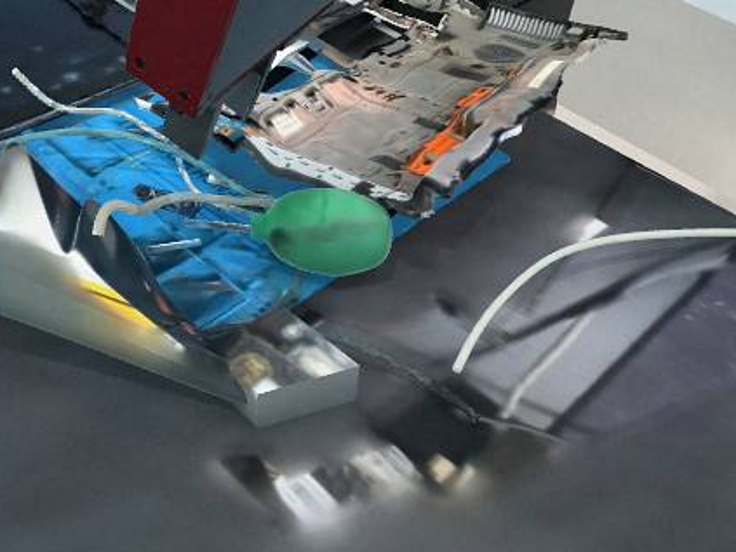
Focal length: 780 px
the surface at (352, 105) distance from viewpoint: 0.631 m.
camera-to-surface at (477, 131) distance: 0.551 m.
the laptop bottom case near (347, 136) distance from lens: 0.590 m.
the green bulb near (348, 234) compared to the surface at (493, 162), nearer: The green bulb near (348, 234).
depth to the dark grey cable near (364, 350): 0.469 m.
larger camera distance the surface at (521, 46) or the surface at (152, 230): The surface at (521, 46).
